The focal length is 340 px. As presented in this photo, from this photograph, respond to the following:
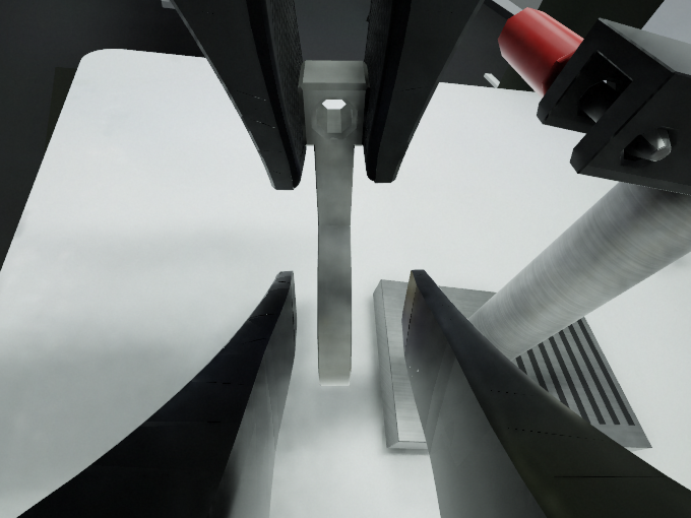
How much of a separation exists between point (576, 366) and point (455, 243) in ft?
0.353

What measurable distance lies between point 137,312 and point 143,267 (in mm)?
28

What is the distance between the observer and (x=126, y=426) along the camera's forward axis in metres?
0.146

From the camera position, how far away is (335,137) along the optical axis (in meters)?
0.072

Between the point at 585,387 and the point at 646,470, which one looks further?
the point at 585,387

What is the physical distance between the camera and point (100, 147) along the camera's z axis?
23.5cm

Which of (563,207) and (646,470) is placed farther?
(563,207)

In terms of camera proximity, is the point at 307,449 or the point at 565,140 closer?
the point at 307,449

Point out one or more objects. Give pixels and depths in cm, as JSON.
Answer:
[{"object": "grey bar", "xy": [335, 290], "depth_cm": 8.8}]

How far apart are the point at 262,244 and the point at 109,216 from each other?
93mm

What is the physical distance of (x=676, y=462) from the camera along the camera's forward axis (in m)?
0.196

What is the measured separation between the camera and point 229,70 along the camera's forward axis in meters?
0.050

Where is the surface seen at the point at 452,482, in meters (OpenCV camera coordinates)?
(0.019, 0.040, 0.063)

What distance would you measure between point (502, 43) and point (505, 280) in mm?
179

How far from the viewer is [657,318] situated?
0.263 m

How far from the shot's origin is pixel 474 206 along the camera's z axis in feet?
0.966

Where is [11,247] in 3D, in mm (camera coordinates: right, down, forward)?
(-179, -6, 179)

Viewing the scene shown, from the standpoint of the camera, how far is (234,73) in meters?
0.050
